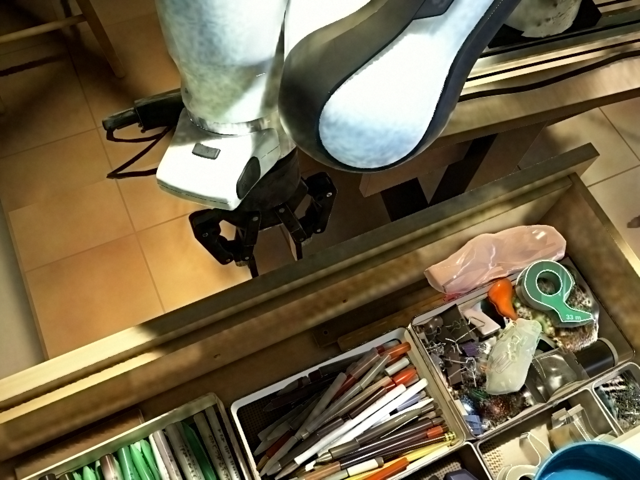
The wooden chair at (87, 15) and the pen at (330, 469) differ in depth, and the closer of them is the pen.
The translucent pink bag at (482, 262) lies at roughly 0.692 m from the camera.
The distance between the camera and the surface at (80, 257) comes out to 1.512 m.
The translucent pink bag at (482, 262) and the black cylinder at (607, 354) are 0.179 m apart.
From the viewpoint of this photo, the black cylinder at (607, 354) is 0.686 m away.
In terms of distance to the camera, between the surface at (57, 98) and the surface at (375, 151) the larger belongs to the surface at (57, 98).
